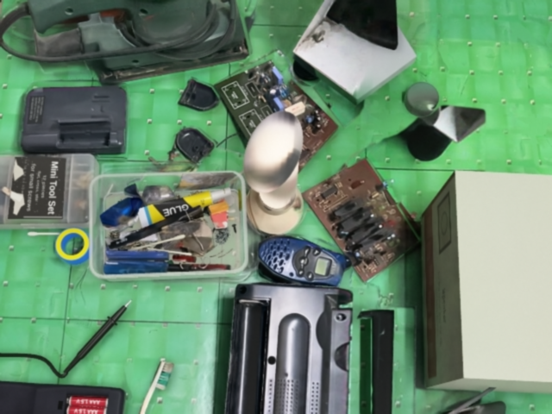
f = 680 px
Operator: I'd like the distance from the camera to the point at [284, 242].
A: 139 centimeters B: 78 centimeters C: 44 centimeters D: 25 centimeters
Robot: B
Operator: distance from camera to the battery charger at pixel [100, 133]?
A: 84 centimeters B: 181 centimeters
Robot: A
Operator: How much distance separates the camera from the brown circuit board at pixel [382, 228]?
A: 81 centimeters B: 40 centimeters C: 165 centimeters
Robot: A
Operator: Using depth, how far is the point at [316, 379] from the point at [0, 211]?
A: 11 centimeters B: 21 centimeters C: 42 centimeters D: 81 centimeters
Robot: C
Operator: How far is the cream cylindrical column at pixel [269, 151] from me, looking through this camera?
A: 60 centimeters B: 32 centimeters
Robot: A
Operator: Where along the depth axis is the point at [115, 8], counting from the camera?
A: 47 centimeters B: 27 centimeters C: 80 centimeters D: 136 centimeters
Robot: C
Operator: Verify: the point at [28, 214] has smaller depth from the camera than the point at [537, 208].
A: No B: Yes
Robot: A
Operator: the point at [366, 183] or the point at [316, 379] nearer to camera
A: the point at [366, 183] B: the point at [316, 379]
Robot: B
